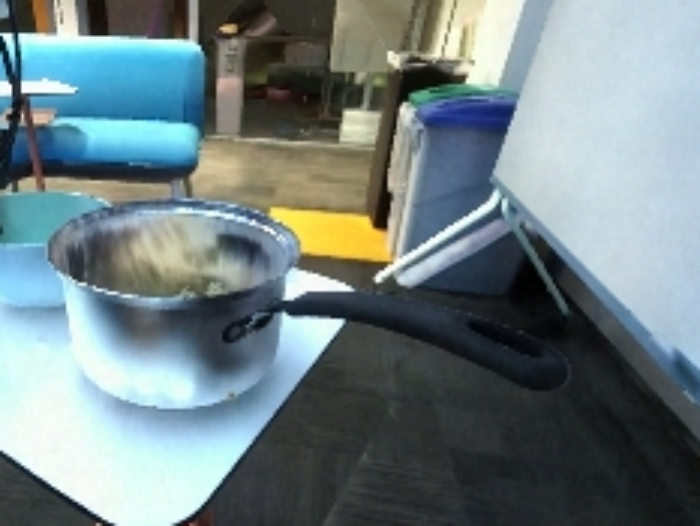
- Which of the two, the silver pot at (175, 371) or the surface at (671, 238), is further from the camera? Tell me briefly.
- The surface at (671, 238) is the farther one.
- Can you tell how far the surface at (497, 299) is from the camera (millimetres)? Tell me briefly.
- I'd estimate 2102 mm.
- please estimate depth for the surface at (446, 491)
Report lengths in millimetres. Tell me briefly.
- Close to 1105 mm.
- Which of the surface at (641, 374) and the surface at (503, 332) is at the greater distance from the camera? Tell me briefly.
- The surface at (641, 374).
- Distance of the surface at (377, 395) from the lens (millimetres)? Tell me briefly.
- About 1377 mm from the camera.
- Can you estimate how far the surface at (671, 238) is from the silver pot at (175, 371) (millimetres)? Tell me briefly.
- Around 863 mm, point to point.
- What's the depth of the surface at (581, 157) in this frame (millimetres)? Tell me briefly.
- I'd say 1277 mm.
